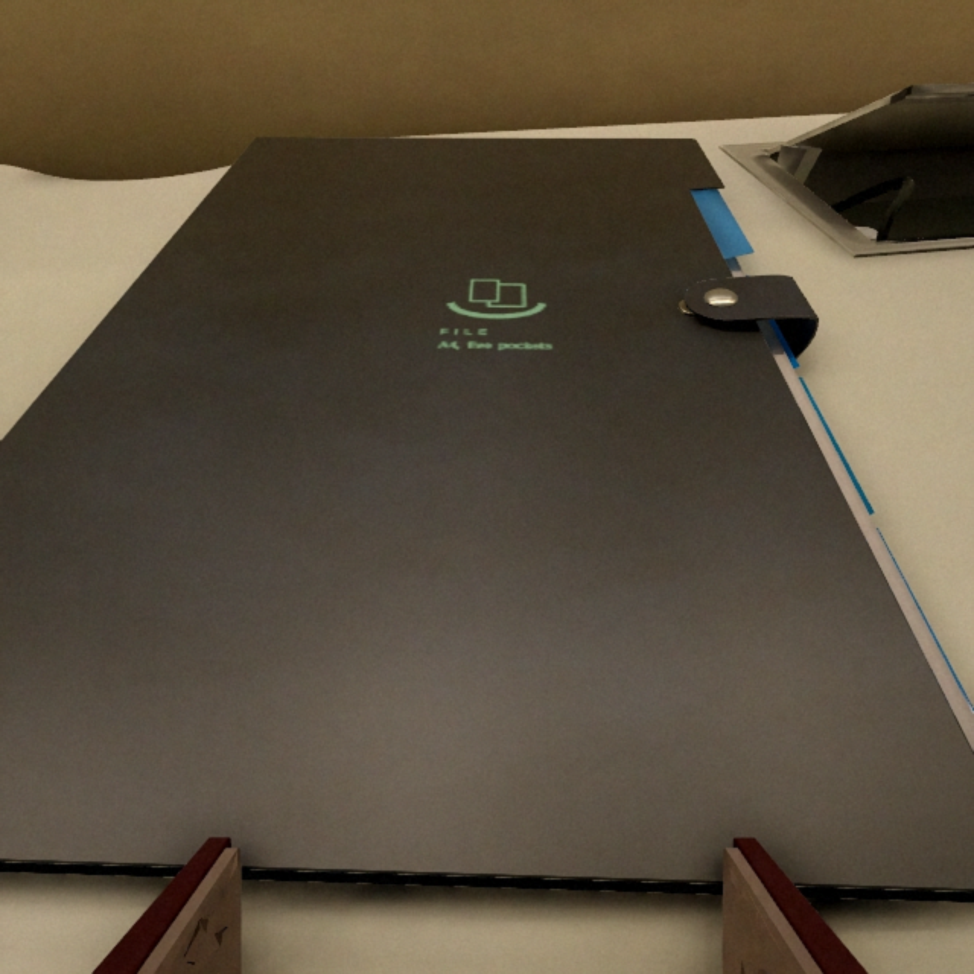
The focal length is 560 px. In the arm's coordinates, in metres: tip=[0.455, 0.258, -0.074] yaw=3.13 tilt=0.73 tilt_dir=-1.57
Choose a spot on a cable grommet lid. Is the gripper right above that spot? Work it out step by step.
Cable grommet lid: at (932, 128)
Spot straight below the gripper: (482, 920)
Gap right in the picture: about 0.234 m
Gap up in the picture: about 0.329 m
Picture right, in the arm's axes = (cos(yaw), sin(yaw)) = (cos(3.13), sin(3.13)) = (-1.000, 0.012)
Picture up, in the arm's axes = (-sin(yaw), cos(yaw)) = (-0.012, -1.000)
Move = gap right * picture right + gap up * picture up = 0.234 * (-1.000, 0.012) + 0.329 * (-0.012, -1.000) = (-0.238, -0.326) m
New position = tip + move = (0.455, 0.258) + (-0.238, -0.326) = (0.217, -0.068) m
Distance to move = sqrt((-0.238)^2 + (-0.326)^2) = 0.404 m
Lined up (within 0.02 m)? 0.404 >= 0.02, so no
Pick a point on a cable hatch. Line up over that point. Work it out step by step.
Cable hatch: at (843, 175)
Spot straight below the gripper: (482, 920)
Gap right in the picture: about 0.224 m
Gap up in the picture: about 0.372 m
Picture right, in the arm's axes = (cos(yaw), sin(yaw)) = (cos(3.13), sin(3.13)) = (-1.000, 0.012)
Picture up, in the arm's axes = (-sin(yaw), cos(yaw)) = (-0.012, -1.000)
Move = gap right * picture right + gap up * picture up = 0.224 * (-1.000, 0.012) + 0.372 * (-0.012, -1.000) = (-0.228, -0.369) m
New position = tip + move = (0.455, 0.258) + (-0.228, -0.369) = (0.227, -0.111) m
Distance to move = sqrt((-0.228)^2 + (-0.369)^2) = 0.434 m
Lined up to begin with (within 0.02 m)? 0.434 >= 0.02, so no
